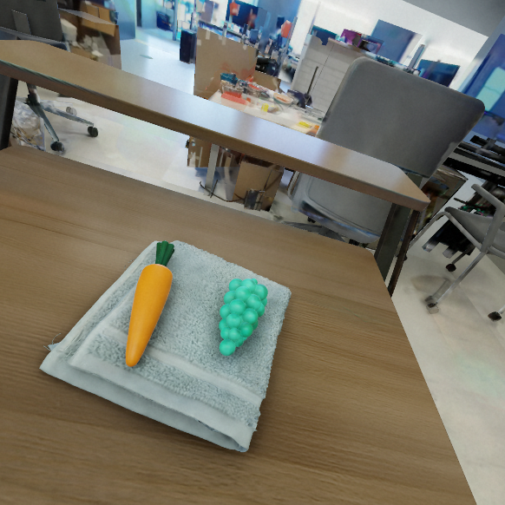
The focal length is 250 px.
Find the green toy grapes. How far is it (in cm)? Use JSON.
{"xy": [242, 303], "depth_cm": 23.0}
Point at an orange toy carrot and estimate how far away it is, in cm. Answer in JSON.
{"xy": [156, 279], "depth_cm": 23.2}
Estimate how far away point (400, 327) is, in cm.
34.8
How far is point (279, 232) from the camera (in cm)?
43.1
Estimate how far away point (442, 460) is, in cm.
23.6
